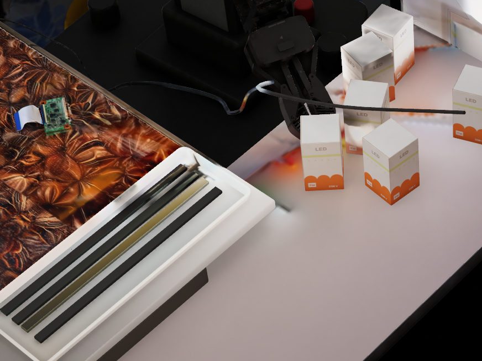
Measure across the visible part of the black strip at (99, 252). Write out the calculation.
Real size ≈ 29.7 cm
Edge pixels: (14, 322), (196, 173)
Size in the image = √((196 − 14)² + (322 − 173)²) = 235 px
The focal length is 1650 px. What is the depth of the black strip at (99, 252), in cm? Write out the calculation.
Distance from the camera = focal length × real size / size in the image = 1650 × 29.7 / 235 = 208.5 cm
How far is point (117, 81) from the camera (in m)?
2.862
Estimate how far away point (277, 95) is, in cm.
204.8
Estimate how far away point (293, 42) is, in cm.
210.3
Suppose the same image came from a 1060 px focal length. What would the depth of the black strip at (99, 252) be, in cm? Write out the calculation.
Distance from the camera = focal length × real size / size in the image = 1060 × 29.7 / 235 = 134.0 cm
